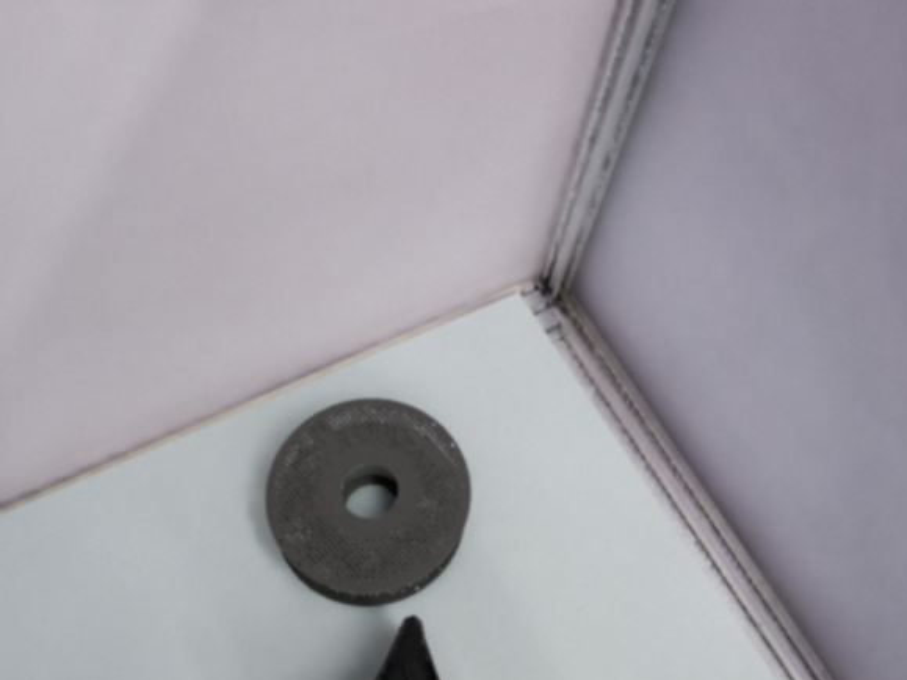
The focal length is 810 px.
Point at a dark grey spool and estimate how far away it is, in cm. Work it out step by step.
Pixel: (376, 464)
Opposite edges: (333, 600), (399, 402)
Span in pixels = √((399 − 333)² + (600 − 402)²) = 209 px
Real span ≈ 21.0 cm
Distance = focal length × real span / span in pixels = 810 × 21.0 / 209 = 81.4 cm
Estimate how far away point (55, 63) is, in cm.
46.1
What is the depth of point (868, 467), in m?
0.690
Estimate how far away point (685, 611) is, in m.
0.850
